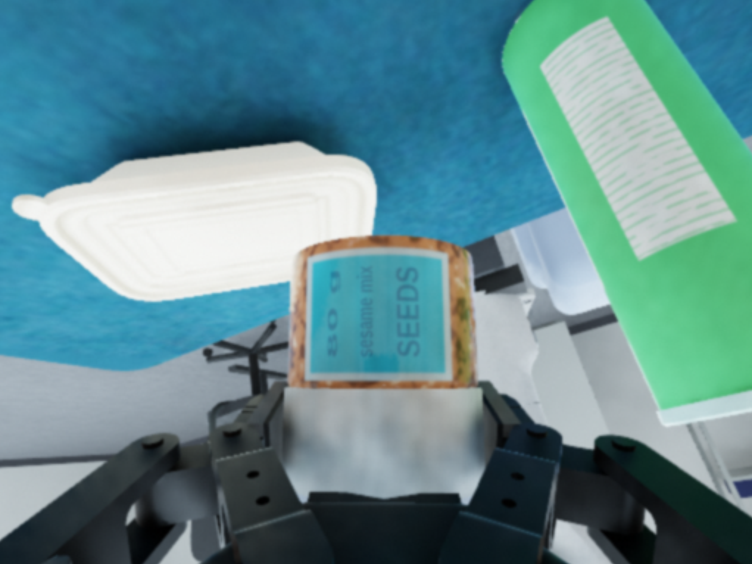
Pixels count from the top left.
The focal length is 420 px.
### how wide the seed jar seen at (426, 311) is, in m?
about 0.057 m

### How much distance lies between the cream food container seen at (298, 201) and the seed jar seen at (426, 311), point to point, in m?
about 0.155 m

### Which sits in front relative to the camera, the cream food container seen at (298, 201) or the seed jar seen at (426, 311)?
the seed jar

